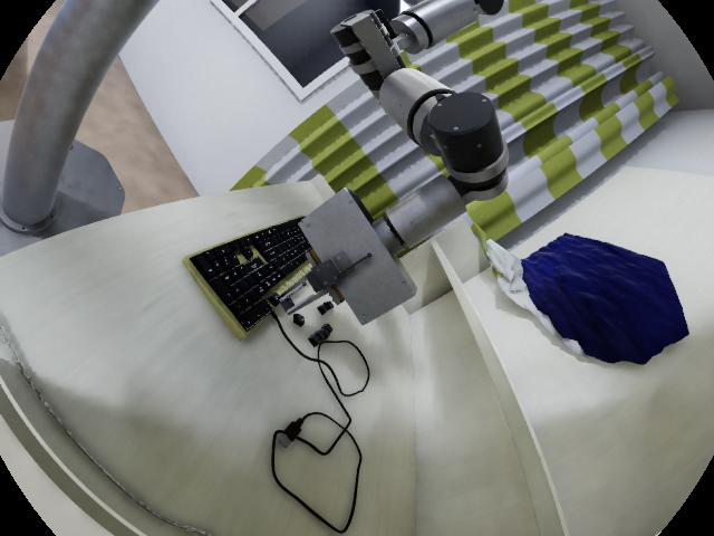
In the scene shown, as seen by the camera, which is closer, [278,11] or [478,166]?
[478,166]

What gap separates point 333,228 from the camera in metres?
0.317

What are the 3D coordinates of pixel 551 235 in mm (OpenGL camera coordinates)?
(708, 120, -833)

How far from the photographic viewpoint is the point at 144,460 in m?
0.136

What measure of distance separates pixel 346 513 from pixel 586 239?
2.863 ft

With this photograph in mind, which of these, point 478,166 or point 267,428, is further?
point 267,428

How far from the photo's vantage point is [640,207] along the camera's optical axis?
1.761 ft

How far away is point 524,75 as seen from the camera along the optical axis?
0.830 m

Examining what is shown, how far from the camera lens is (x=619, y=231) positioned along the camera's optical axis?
55.9 cm

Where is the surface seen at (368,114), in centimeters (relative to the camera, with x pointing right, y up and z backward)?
(4.9, 63.6, -103.1)

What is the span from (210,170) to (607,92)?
2.274 metres

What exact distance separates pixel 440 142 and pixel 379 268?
0.149 m

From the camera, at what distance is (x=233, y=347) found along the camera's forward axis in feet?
0.978

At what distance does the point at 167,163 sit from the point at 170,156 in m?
0.084

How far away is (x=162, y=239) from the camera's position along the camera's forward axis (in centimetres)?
28.1

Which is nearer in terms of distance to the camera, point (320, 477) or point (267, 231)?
point (320, 477)

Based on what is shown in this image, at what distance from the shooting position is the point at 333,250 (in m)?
0.320
